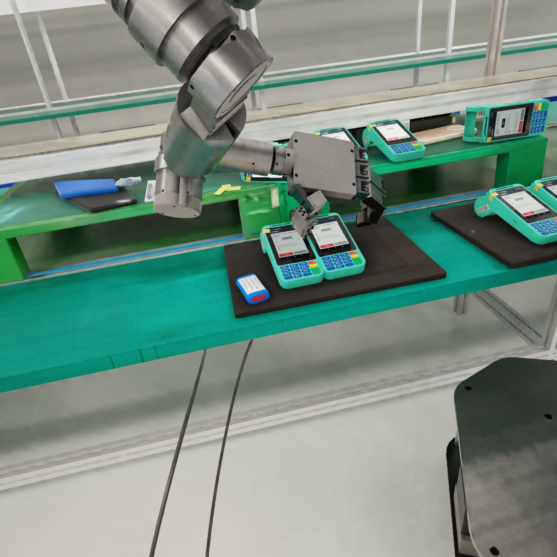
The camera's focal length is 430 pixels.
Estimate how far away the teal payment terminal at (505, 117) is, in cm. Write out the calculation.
True size: about 7.9 cm
Opposite edges: (504, 102), (508, 139)
Size in pixels = sqrt((508 - 504)^2 + (139 - 102)^2) = 37 px
Depth = focal length * true size / size in pixels = 430 * 7.9 / 37 = 91.8 cm
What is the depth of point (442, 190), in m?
1.042
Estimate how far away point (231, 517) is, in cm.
112.0
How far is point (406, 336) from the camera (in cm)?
167.3
